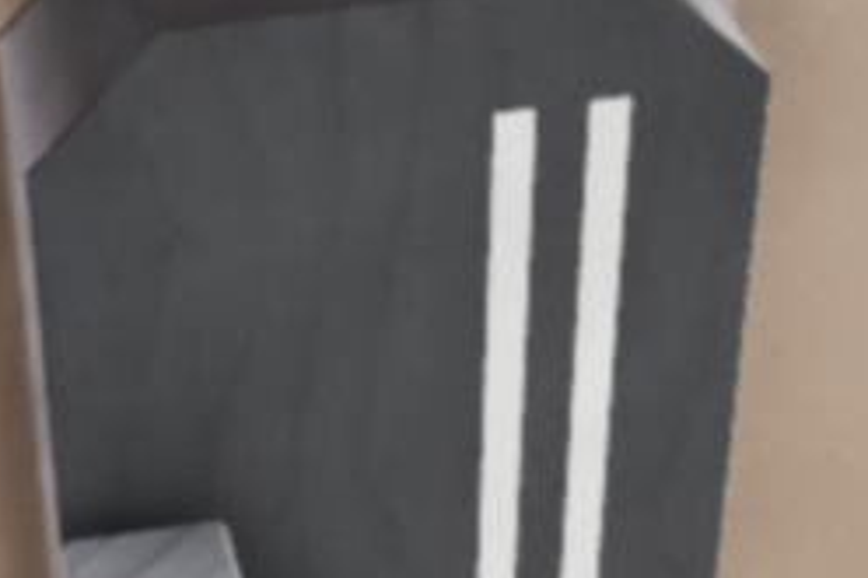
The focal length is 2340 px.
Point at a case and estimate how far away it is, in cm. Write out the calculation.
Pixel: (316, 303)
Edges: (21, 364), (748, 290)
Span in the image = sqrt((748 - 21)^2 + (364 - 290)^2) = 731 px
Physical span: about 5.5 cm
Distance = focal length * physical span / span in the image = 2340 * 5.5 / 731 = 17.6 cm
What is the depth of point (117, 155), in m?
0.16
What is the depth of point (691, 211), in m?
0.17
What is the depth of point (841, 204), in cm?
21.8
